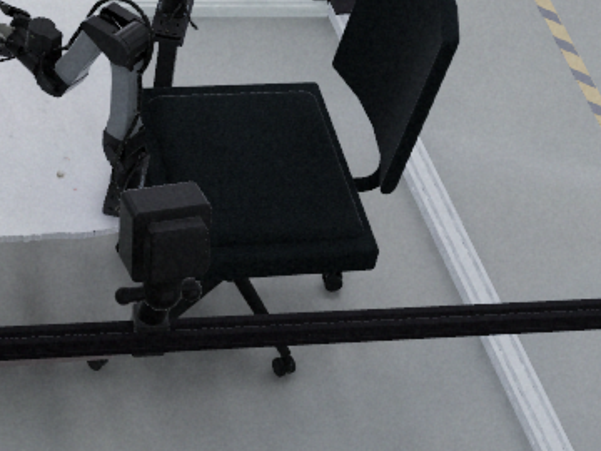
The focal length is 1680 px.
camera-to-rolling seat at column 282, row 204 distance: 3.84 m
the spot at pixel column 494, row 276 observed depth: 4.46 m
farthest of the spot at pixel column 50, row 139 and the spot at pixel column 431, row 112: the spot at pixel column 431, row 112
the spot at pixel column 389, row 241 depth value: 4.49 m
